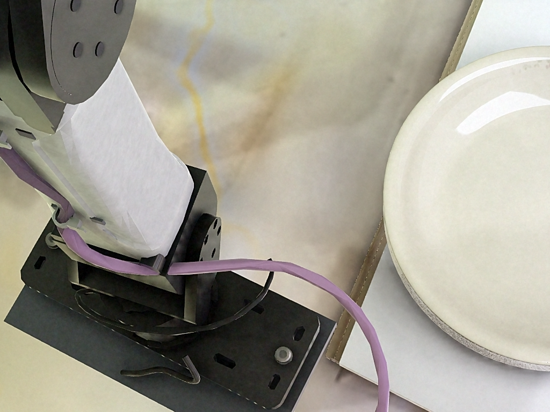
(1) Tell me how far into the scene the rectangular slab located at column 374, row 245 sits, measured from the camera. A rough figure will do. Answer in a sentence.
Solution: The rectangular slab located at column 374, row 245 lies at roughly 102cm from the camera.
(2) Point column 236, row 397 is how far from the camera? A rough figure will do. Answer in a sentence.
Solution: From the lens, point column 236, row 397 is about 65cm away.
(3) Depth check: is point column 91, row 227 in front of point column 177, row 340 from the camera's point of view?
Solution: yep
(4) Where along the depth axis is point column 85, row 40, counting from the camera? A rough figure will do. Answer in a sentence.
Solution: In camera coordinates, point column 85, row 40 has a depth of 30cm.
